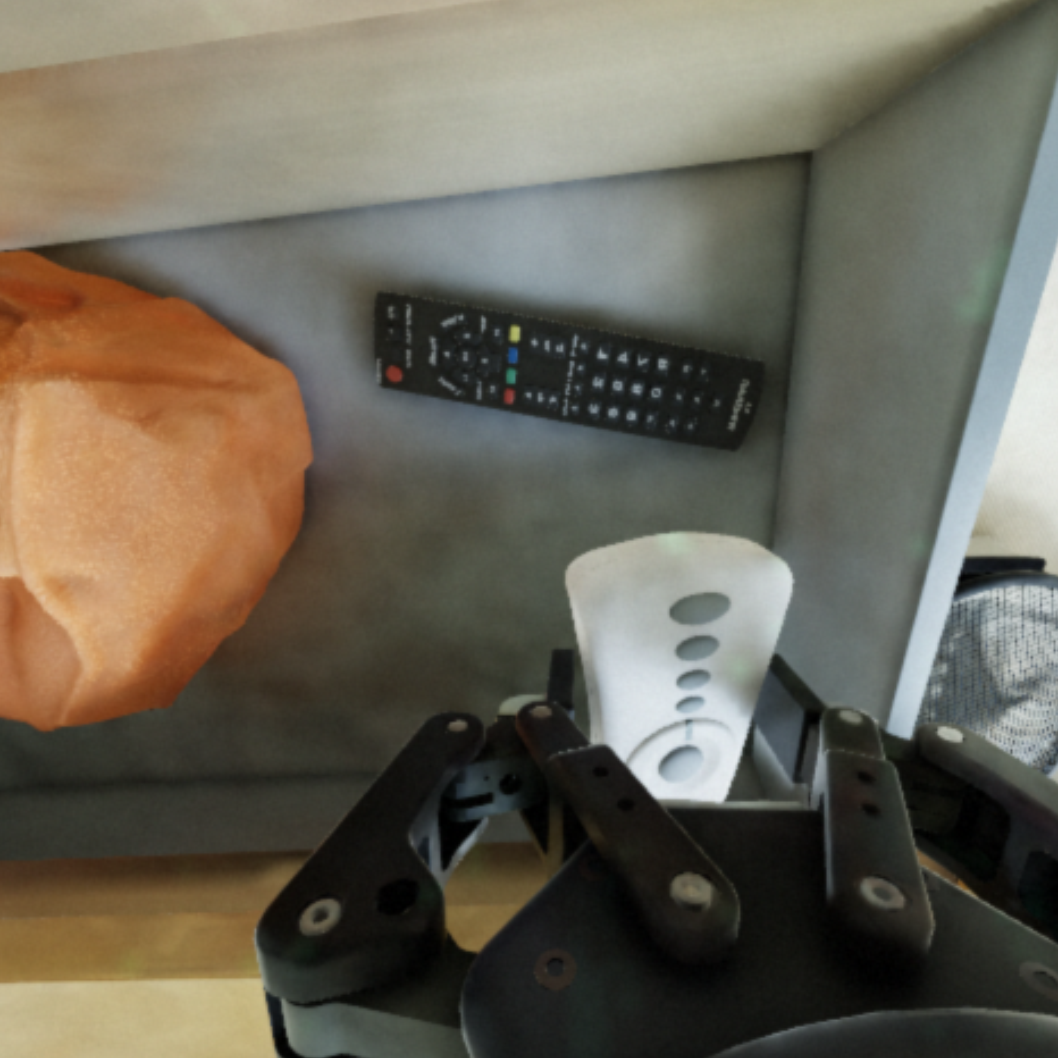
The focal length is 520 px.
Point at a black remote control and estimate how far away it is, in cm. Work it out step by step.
Position in the image: (466, 366)
Edges: (372, 336), (758, 409)
Apparent span = sqrt((758 - 372)**2 + (409 - 336)**2) = 393 px
True span ~ 21.0 cm
Depth = focal length * true span / apparent span = 520 * 21.0 / 393 = 27.8 cm
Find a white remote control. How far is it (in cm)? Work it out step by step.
Position in the image: (661, 661)
Edges: (583, 667), (767, 667)
Apparent span = 767 - 583 = 184 px
True span ~ 5.2 cm
Depth = focal length * true span / apparent span = 520 * 5.2 / 184 = 14.7 cm
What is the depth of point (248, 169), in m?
0.186
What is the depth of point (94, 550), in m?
0.192
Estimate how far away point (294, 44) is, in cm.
10.9
